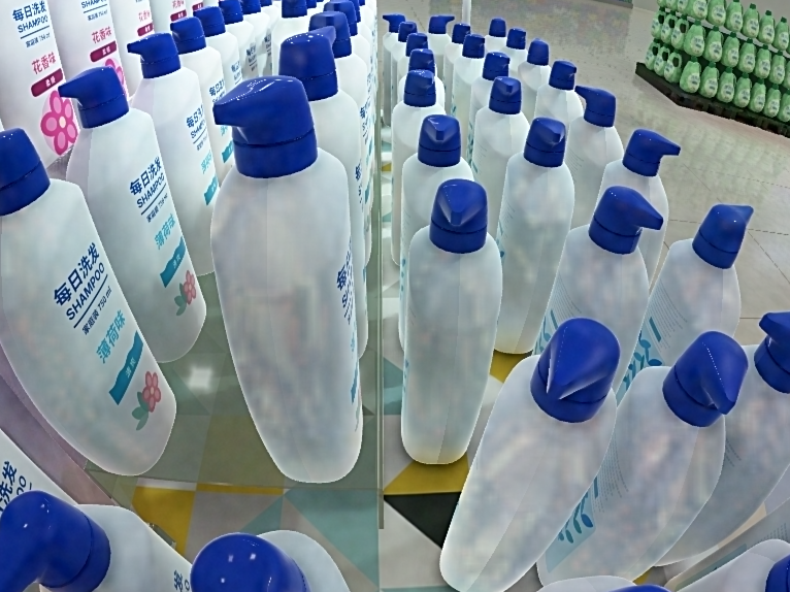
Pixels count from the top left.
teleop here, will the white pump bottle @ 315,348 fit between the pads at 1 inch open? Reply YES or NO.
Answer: NO
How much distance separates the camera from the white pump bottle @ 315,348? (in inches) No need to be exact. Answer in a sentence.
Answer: The depth of the white pump bottle @ 315,348 is 8 inches.
